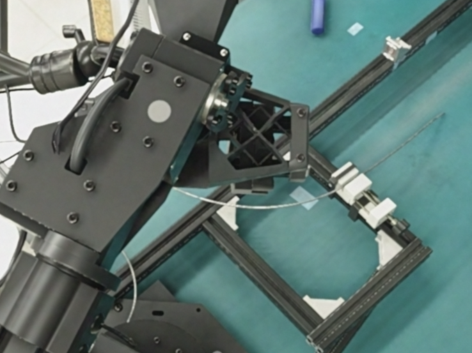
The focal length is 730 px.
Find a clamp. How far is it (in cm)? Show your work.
Pixel: (362, 202)
Edge pixels: (352, 220), (377, 194)
Size in pixels = sqrt((377 - 352)**2 + (220 - 194)**2) = 36 px
True size ~ 3.8 cm
Depth = focal length * true size / size in pixels = 730 * 3.8 / 36 = 77.1 cm
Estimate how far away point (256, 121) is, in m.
0.47
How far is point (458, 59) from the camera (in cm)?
85.8
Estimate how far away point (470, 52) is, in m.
0.86
